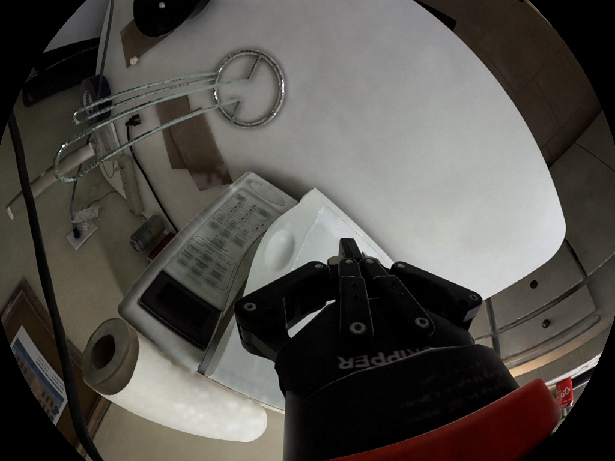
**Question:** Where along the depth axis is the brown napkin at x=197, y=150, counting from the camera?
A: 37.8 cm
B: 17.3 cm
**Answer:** A

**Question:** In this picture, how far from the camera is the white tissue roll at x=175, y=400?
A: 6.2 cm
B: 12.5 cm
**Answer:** B

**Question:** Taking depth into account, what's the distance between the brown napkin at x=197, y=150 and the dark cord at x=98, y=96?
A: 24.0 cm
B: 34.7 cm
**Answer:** B

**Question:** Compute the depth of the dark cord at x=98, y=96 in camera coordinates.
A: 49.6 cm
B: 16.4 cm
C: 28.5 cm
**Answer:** C

